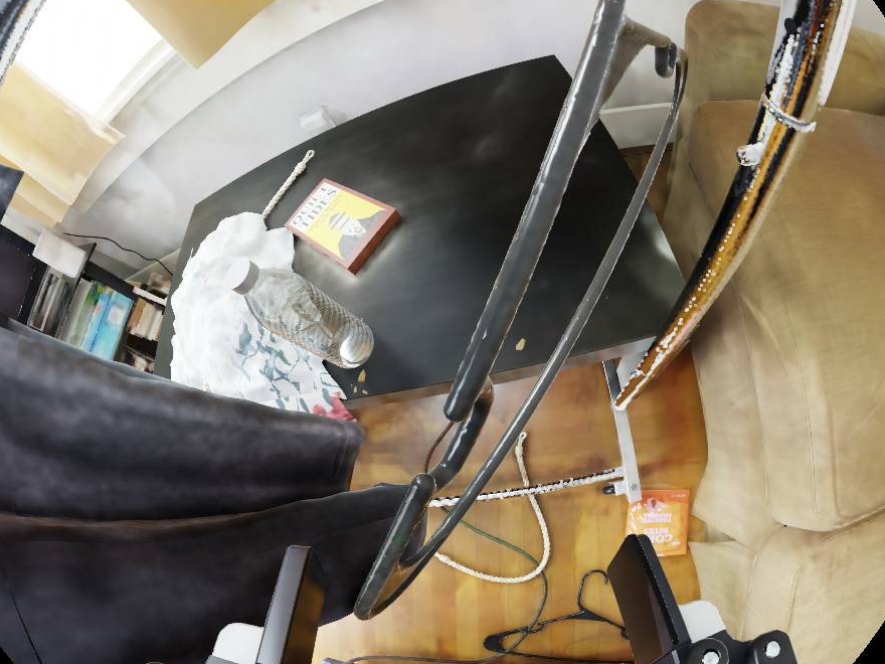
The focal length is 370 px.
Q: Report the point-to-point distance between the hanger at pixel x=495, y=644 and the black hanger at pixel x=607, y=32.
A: 946 mm
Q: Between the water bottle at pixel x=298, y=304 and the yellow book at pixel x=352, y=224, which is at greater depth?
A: The yellow book is deeper.
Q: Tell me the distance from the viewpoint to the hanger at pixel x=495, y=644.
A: The hanger at pixel x=495, y=644 sits about 593 mm away.
